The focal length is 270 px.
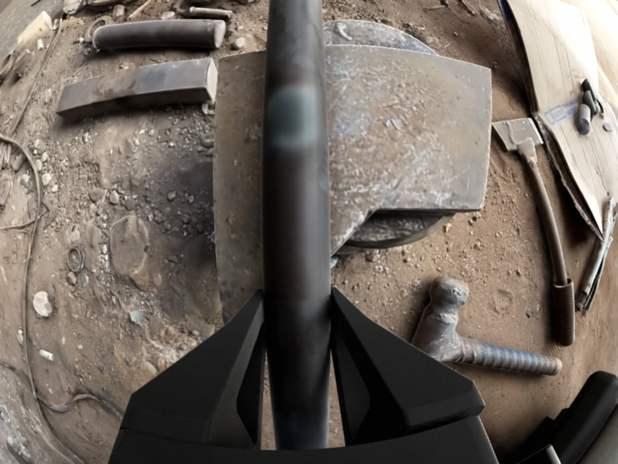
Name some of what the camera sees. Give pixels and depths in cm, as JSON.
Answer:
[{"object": "hatchet", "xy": [519, 133], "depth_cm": 25.4}, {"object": "cord", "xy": [28, 255], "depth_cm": 21.4}, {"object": "grey hammer", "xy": [453, 296], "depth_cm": 20.8}, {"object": "steel bar", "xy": [103, 93], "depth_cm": 20.2}, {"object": "dark round rod", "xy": [127, 37], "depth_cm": 20.7}, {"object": "dark metal pipe", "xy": [296, 413], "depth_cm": 9.4}]

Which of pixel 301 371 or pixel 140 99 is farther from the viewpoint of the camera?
pixel 140 99

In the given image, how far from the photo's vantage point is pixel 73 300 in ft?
0.741

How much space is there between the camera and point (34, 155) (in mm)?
225

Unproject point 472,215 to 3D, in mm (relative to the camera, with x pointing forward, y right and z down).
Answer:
(254, 179, -18)

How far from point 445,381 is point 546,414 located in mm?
499

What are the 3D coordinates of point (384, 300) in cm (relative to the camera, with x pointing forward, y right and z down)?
(24.0, 7.2, 6.5)

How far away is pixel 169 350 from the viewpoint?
22.2cm

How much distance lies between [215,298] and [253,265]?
0.125 m

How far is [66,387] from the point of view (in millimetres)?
205

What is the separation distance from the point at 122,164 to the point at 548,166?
552 mm

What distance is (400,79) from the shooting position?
12.8 centimetres

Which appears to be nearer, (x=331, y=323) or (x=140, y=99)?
(x=331, y=323)

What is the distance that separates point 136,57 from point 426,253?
408 mm

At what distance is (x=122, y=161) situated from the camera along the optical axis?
0.229m

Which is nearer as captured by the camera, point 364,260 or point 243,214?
point 243,214

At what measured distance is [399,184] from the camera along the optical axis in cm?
12.9

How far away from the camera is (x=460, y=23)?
0.272 meters
